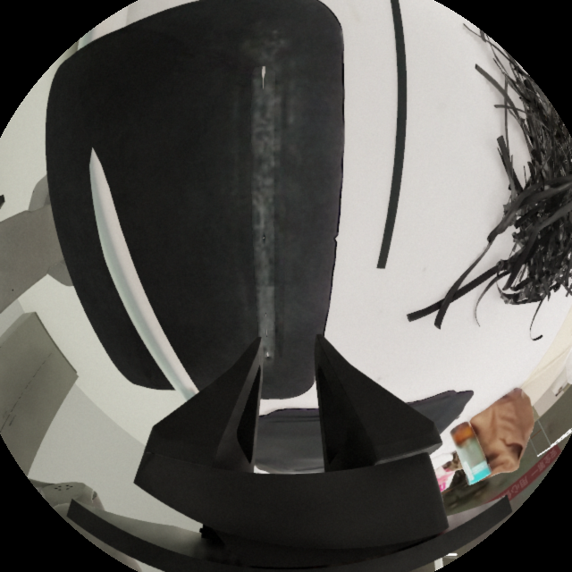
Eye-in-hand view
[request] which one closer to camera, the black panel at (241, 232) or the brown bag at (495, 423)?
a. the black panel
b. the brown bag
[reply] a.
[request] which one closer to camera, the loose black strip at (473, 284) or the bottle at (466, 441)?
a. the loose black strip
b. the bottle
[reply] a.
[request] which one closer to camera, the thin black strip at (400, 134) or the surface at (105, 300)?
a. the thin black strip at (400, 134)
b. the surface at (105, 300)
[reply] a.
[request] which one closer to camera, the surface at (256, 330) or the surface at (290, 86)?
a. the surface at (256, 330)
b. the surface at (290, 86)
[reply] b.
[request] which one closer to camera, the surface at (147, 259) or the surface at (190, 75)?
a. the surface at (147, 259)
b. the surface at (190, 75)
[reply] b.
[request] which one closer to camera, the surface at (218, 116) or the surface at (478, 423)?
a. the surface at (218, 116)
b. the surface at (478, 423)
[reply] a.
[request] What distance separates the surface at (218, 116) from the black panel at (241, 232)?
a. 6 inches
b. 9 inches
c. 4 inches
[reply] c.
[request] Distance from the surface at (256, 330) to the loose black strip at (473, 284)?
a. 13 inches
b. 9 inches
[reply] b.
